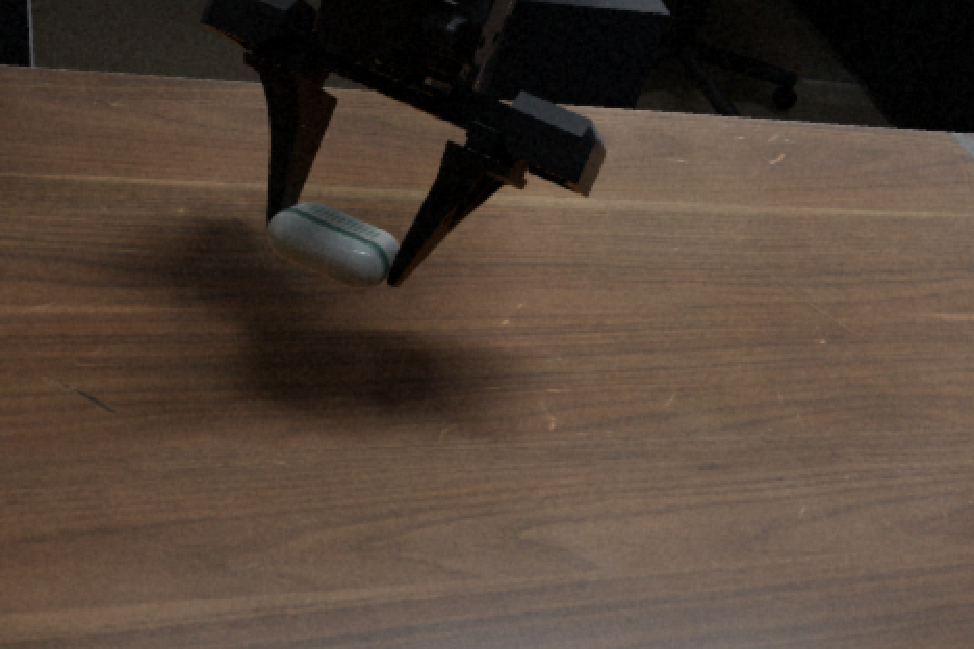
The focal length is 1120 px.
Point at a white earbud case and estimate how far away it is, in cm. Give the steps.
Location: (342, 250)
Endpoints: (272, 218), (390, 269)
Apparent size = √((390 - 272)² + (269 - 218)²) = 129 px
Actual size ≈ 5.9 cm
Depth = focal length × actual size / apparent size = 1120 × 5.9 / 129 = 51.2 cm
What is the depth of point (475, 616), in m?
0.47
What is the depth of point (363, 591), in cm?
46.8
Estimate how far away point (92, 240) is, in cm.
58.0
